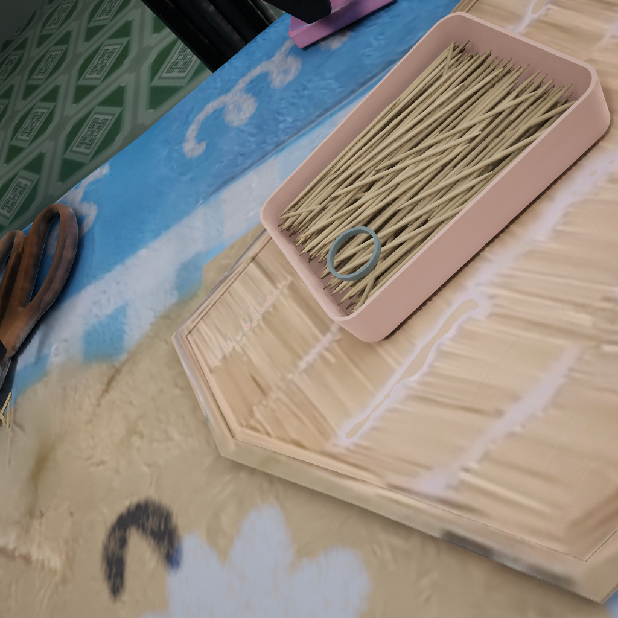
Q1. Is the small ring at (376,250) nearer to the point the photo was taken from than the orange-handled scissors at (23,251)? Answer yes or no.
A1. Yes.

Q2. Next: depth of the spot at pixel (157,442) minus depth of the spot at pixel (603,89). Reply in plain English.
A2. The difference in camera distance, the spot at pixel (157,442) minus the spot at pixel (603,89), is 6.9 cm.

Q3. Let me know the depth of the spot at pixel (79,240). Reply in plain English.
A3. Along the camera's viewing axis, the spot at pixel (79,240) is 39.3 cm out.

